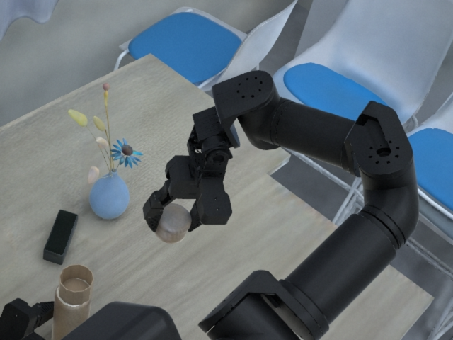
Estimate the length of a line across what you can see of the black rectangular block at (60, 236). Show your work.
Physical size ≈ 4.6 cm
Edge pixels: (50, 233), (71, 241)
Size in pixels = √((71 - 50)² + (241 - 233)²) = 22 px
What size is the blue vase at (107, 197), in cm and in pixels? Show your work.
Physical size ≈ 9.0 cm
Edge pixels: (92, 210), (125, 184)
Size in pixels = √((125 - 92)² + (210 - 184)²) = 42 px
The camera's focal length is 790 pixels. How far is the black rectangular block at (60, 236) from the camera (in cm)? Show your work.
Distance from the camera = focal length · physical size / size in pixels = 790 · 4.6 / 22 = 165.2 cm
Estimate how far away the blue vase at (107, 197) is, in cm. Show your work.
Distance from the camera = focal length · physical size / size in pixels = 790 · 9.0 / 42 = 169.3 cm
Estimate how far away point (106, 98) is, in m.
1.525
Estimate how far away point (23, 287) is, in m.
1.543
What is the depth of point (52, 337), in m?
1.446
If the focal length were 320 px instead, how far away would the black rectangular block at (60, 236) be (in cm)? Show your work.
Distance from the camera = focal length · physical size / size in pixels = 320 · 4.6 / 22 = 66.9 cm
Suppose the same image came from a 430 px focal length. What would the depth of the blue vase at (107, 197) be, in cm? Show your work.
Distance from the camera = focal length · physical size / size in pixels = 430 · 9.0 / 42 = 92.1 cm
